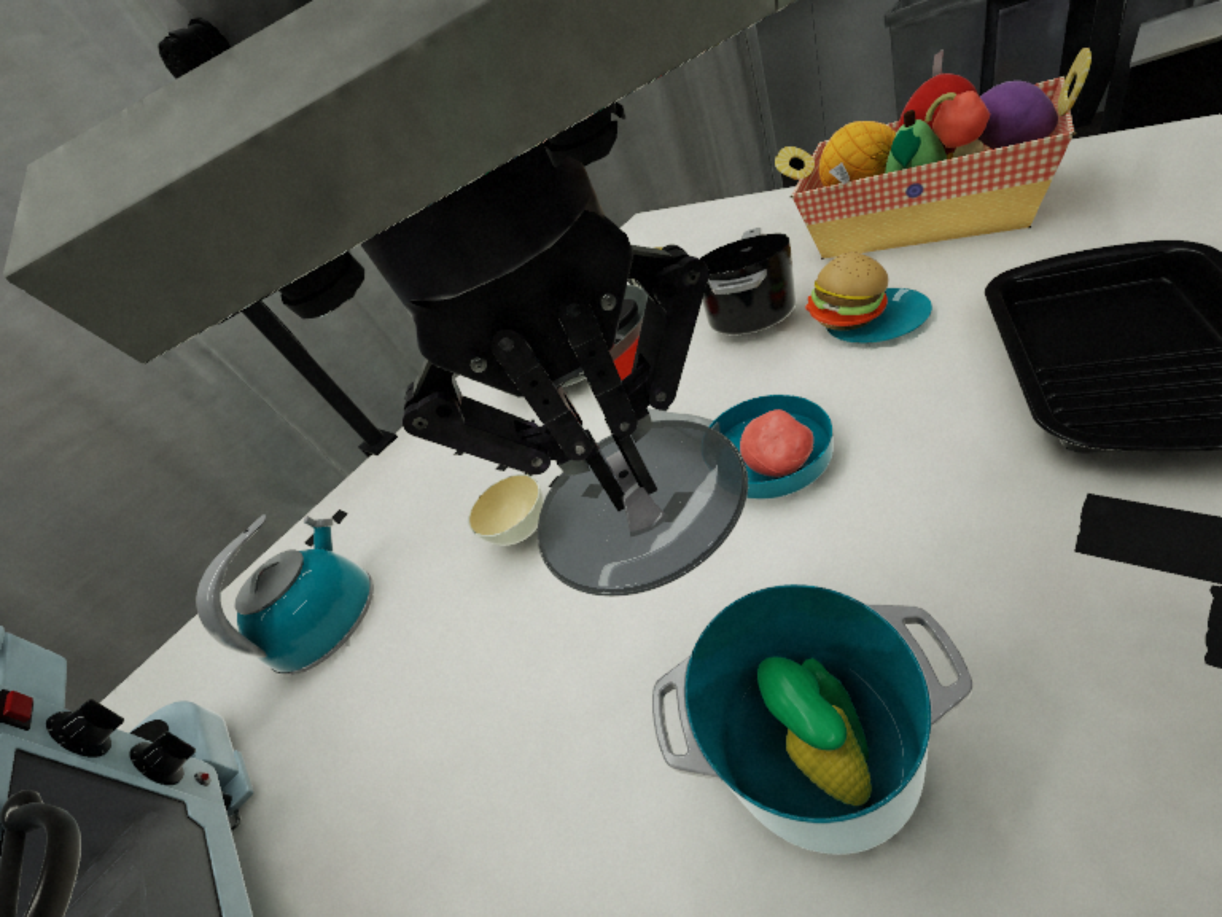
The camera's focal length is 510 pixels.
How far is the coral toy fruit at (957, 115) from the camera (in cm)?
52.9
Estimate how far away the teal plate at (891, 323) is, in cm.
56.9
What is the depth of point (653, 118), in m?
1.523
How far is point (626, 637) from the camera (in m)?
0.399
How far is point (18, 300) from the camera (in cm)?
67.8
